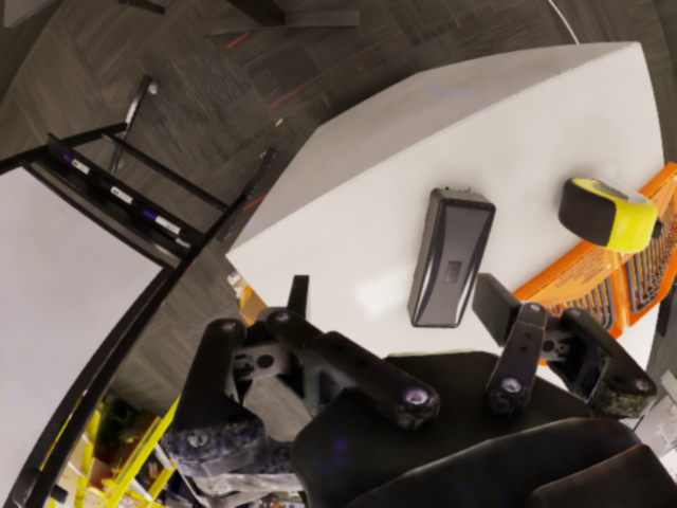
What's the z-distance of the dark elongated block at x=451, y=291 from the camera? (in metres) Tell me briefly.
Roughly 0.262 meters from the viewpoint.
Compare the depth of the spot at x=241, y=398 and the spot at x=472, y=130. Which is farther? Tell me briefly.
The spot at x=472, y=130, I'd say.
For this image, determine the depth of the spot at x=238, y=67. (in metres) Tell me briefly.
About 1.099 meters.
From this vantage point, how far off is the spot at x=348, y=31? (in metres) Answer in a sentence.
The depth is 1.032 meters.
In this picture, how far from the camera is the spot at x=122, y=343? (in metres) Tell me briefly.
About 0.488 meters.
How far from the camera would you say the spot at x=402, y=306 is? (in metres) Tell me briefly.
Looks like 0.304 meters.
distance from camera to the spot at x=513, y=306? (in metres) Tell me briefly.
About 0.121 meters from the camera.
